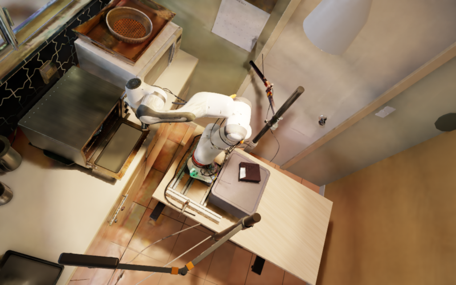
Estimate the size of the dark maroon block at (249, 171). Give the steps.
Actual size ≈ 12.2 cm
Edge pixels: (248, 182), (250, 163)
Size in pixels = √((250 − 248)² + (182 − 163)²) = 19 px
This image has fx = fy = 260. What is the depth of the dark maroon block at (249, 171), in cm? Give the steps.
Depth = focal length × actual size ÷ size in pixels = 260 × 12.2 ÷ 19 = 166.9 cm
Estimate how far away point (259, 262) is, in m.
2.297
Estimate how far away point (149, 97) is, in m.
1.135
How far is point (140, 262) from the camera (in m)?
2.123
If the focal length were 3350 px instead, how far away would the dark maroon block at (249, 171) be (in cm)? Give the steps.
Depth = focal length × actual size ÷ size in pixels = 3350 × 12.2 ÷ 19 = 2151.1 cm
